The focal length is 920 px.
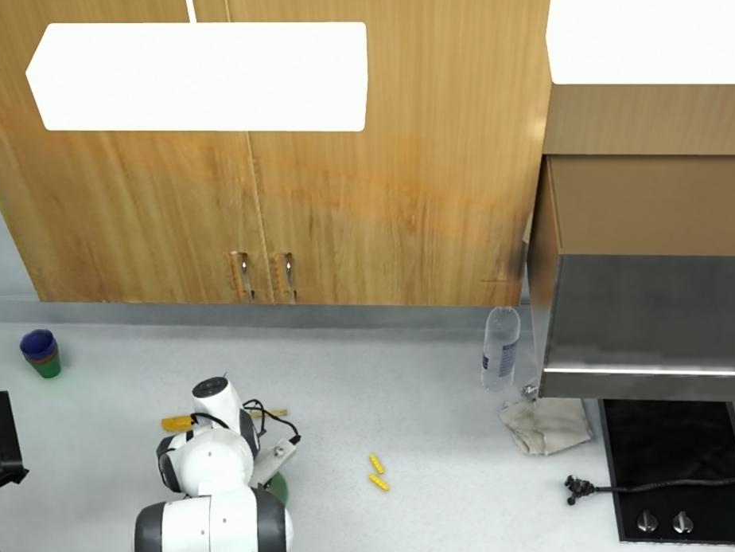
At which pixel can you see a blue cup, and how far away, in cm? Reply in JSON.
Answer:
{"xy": [34, 340], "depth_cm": 220.2}

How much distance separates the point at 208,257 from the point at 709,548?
1.17 m

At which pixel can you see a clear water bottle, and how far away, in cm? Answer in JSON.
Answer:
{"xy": [500, 328], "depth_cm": 199.6}

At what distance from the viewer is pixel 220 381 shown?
1.70m

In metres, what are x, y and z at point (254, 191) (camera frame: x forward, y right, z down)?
(1.501, -0.183, -0.137)

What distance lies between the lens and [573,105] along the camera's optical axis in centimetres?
134.7

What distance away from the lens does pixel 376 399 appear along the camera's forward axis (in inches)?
85.06

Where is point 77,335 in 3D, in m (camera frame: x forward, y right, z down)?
(2.312, -0.728, 0.150)

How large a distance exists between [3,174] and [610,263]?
3.160 feet

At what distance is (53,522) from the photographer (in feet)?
6.48

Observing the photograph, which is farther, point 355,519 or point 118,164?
point 355,519

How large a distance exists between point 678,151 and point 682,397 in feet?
1.27

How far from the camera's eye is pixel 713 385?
4.723 feet

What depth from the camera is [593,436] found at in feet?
6.82

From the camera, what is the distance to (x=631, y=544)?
190.8 cm

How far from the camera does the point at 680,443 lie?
2055mm

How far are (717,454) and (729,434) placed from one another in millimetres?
63

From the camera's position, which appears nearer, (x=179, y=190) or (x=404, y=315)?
(x=179, y=190)

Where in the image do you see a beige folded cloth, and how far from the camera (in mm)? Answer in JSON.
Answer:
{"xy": [561, 428], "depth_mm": 2065}

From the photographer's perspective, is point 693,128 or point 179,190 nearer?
point 693,128
